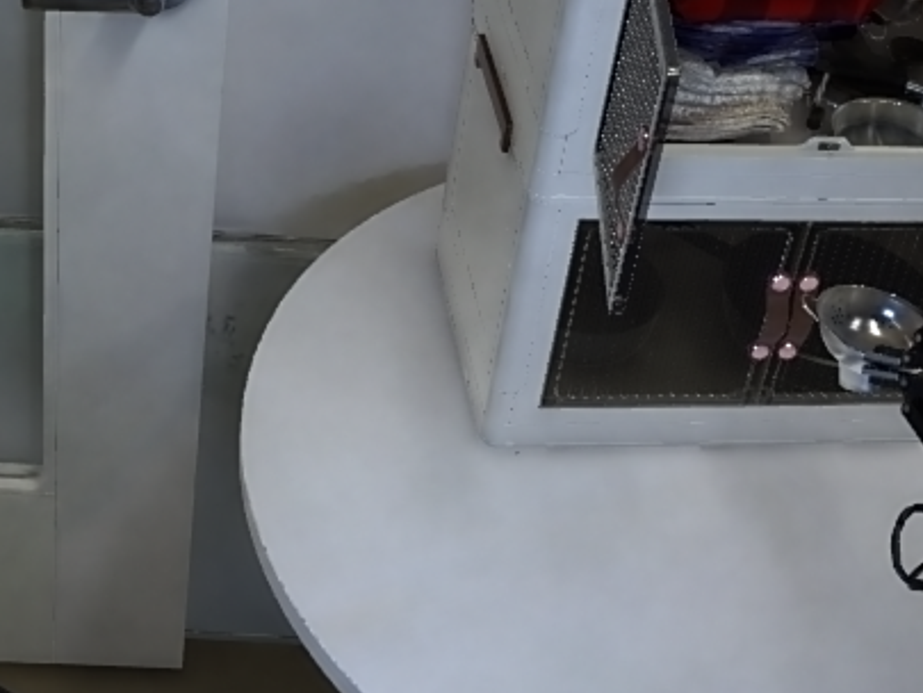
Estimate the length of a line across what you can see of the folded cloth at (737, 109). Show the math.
Real size ≈ 6.2 cm
Endpoints: (734, 138), (744, 66)
Apparent size = √((744 - 734)² + (138 - 66)²) = 73 px
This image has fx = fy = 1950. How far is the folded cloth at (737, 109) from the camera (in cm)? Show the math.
Distance from the camera = focal length × real size / apparent size = 1950 × 6.2 / 73 = 165.6 cm
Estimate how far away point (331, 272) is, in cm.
186.6
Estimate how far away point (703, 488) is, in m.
1.684
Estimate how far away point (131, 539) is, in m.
2.222
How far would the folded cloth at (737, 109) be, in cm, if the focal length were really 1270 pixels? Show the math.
Distance from the camera = focal length × real size / apparent size = 1270 × 6.2 / 73 = 107.9 cm
